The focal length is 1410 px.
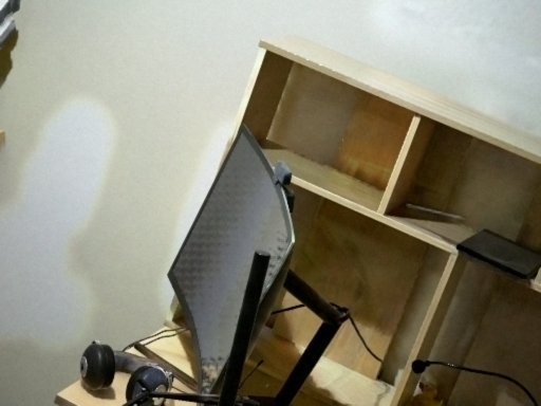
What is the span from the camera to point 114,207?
3.841 metres

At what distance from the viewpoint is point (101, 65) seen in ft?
12.405

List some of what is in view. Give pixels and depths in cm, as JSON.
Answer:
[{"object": "webcam", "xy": [283, 179], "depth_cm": 297.6}, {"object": "black gooseneck fixture", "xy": [417, 365], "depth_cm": 316.4}]

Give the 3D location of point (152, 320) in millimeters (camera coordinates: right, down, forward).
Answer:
(-323, 323, 3860)

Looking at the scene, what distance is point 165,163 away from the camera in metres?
3.767

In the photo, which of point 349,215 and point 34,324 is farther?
point 34,324

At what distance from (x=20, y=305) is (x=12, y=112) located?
0.548m

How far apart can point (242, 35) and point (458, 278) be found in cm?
83.6

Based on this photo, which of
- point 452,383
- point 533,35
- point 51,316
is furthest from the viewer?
point 51,316

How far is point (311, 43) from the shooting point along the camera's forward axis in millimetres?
3497

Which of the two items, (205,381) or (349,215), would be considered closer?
(205,381)

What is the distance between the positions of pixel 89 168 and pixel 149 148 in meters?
0.192

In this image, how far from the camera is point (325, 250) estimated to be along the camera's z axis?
11.778 feet

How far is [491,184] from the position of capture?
3.477m

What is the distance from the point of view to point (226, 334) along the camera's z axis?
2918mm

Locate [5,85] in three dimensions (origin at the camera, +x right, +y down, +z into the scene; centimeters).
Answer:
(-73.1, -32.5, 389.1)

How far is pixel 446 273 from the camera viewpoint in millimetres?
3262

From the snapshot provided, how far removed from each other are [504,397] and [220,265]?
83.3cm
